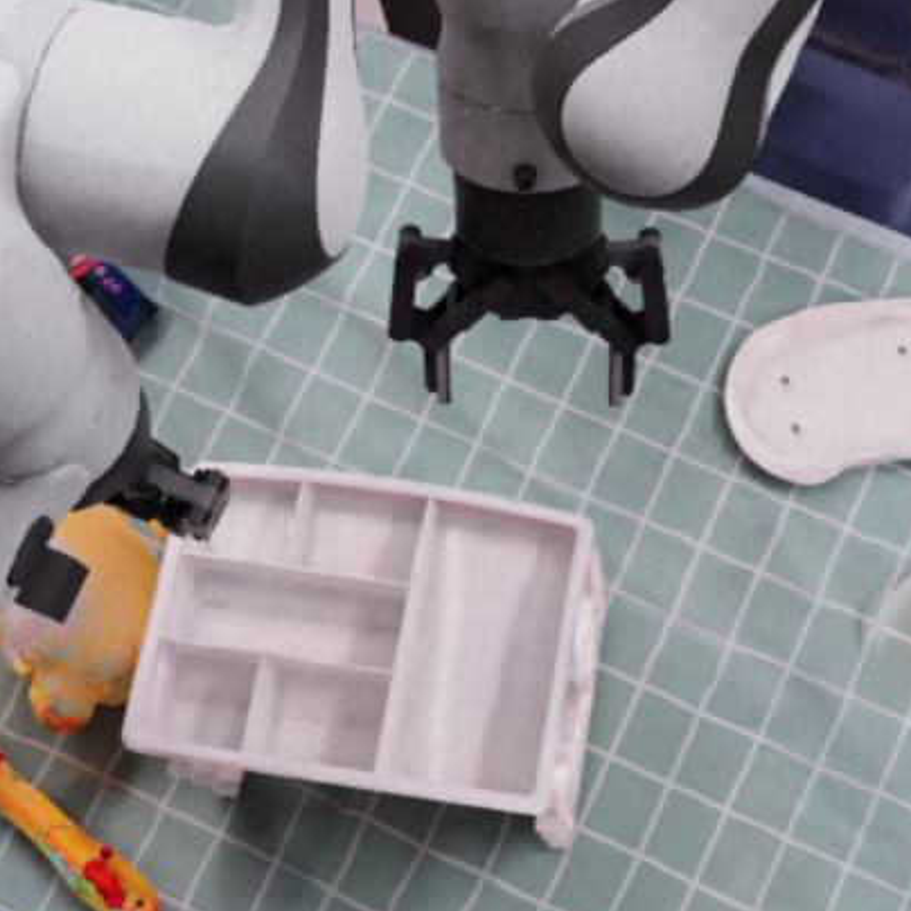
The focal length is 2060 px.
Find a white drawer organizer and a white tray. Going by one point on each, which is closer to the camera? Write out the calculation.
White drawer organizer: pixel (458, 614), depth: about 107.8 cm
White tray: pixel (783, 404), depth: about 129.2 cm
Depths: 107.8 < 129.2
Answer: white drawer organizer
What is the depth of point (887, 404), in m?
1.288
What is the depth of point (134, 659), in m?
1.193
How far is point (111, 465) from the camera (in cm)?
86.4
